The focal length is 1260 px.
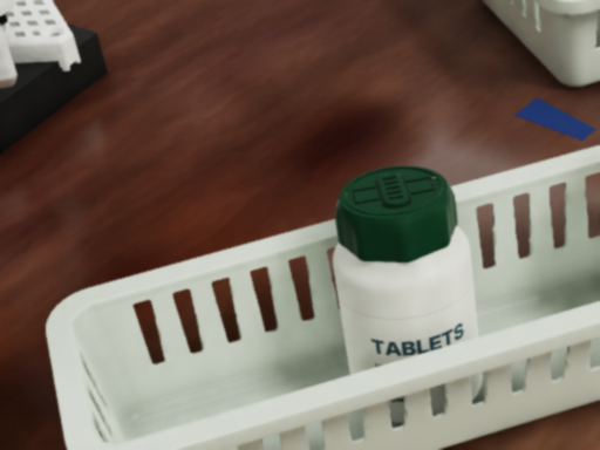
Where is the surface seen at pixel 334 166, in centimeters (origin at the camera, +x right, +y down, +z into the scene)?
(1.5, -2.5, 55.1)

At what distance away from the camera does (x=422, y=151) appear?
0.55 metres

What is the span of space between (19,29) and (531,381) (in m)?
0.32

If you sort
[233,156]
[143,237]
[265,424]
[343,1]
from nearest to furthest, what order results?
[265,424] → [143,237] → [233,156] → [343,1]

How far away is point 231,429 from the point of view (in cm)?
37.2

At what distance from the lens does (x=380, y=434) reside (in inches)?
15.99

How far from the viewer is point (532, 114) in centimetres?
56.1

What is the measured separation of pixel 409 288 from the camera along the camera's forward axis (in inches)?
15.47

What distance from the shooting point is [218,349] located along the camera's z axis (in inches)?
17.55

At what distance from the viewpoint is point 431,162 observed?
1.787 ft

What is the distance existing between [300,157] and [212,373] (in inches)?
5.51

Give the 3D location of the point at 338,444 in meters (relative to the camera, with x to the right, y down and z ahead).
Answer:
(0.012, 0.070, 0.403)

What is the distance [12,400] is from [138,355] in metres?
0.06

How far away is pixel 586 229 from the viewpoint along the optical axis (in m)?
0.46

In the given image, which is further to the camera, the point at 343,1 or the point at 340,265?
the point at 343,1

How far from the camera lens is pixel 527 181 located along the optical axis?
1.448 feet

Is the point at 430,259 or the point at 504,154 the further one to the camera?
the point at 504,154

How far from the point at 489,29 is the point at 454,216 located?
238 millimetres

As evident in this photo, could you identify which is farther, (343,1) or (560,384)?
(343,1)

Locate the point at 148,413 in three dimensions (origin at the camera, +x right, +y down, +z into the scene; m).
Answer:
(-0.054, 0.067, 0.450)

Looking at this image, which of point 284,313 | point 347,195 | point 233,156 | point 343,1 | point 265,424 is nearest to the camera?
point 265,424

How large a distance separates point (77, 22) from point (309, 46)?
0.13m

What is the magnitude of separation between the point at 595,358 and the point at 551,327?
65mm
